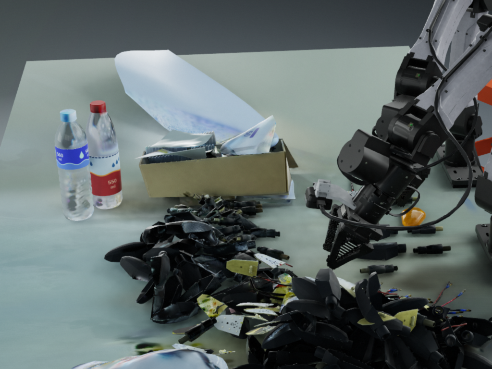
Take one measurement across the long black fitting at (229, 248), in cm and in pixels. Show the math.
Physical size ≈ 8.9 cm
Edges: (206, 253), (255, 244)
Size in the image = √((255 − 206)² + (253 − 244)²) = 50 px
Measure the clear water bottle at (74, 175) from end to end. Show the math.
Physical size ≈ 20.2 cm
Edges: (68, 122), (79, 220)
Size in the image = √((79 − 68)² + (220 − 122)²) = 99 px
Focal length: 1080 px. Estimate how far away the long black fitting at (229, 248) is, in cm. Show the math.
Distance from the camera = focal length × physical size / size in the image = 1080 × 8.9 / 50 = 192.2 cm
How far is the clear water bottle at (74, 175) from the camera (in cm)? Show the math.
Distance from the camera = focal length × physical size / size in the image = 1080 × 20.2 / 99 = 220.4 cm
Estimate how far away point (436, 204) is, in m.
2.170
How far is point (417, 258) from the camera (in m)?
1.964
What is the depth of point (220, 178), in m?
2.162
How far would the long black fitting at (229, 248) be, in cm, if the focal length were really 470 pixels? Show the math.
Distance from the camera = focal length × physical size / size in the image = 470 × 8.9 / 50 = 83.7 cm
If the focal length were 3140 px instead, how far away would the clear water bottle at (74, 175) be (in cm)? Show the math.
Distance from the camera = focal length × physical size / size in the image = 3140 × 20.2 / 99 = 640.7 cm
